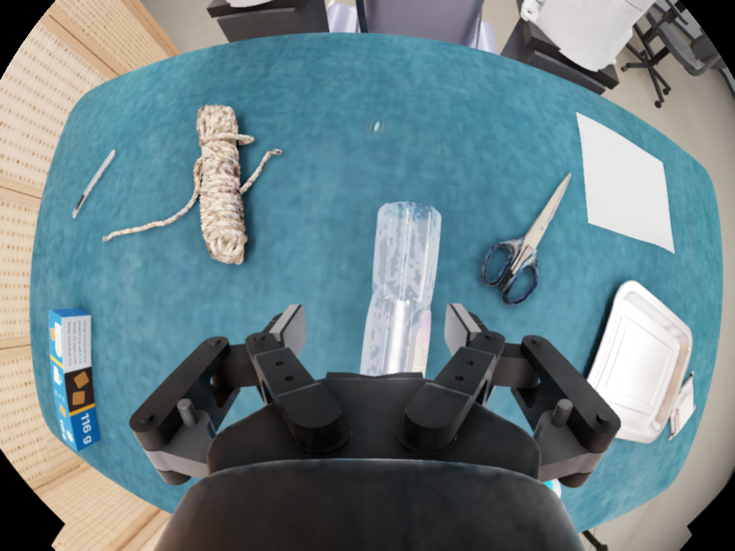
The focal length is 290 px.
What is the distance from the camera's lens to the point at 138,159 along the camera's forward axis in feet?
0.905

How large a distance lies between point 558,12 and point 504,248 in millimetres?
363

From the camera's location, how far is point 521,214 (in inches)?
10.48

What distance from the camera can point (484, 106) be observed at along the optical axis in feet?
0.893

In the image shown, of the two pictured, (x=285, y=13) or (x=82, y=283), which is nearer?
(x=82, y=283)

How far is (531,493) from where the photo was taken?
0.024m

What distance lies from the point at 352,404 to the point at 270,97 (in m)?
0.334

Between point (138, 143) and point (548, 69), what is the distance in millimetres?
608

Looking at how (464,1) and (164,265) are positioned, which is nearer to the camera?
(164,265)

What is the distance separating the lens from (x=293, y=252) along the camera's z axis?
26.7cm

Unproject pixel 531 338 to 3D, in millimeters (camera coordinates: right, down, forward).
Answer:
(64, 25, 98)

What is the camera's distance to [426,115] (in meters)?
0.272

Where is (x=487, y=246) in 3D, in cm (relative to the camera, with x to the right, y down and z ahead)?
(11.9, -2.9, 26.5)

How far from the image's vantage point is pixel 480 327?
124mm

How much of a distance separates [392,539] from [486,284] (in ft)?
0.867

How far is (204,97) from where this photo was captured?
278 mm
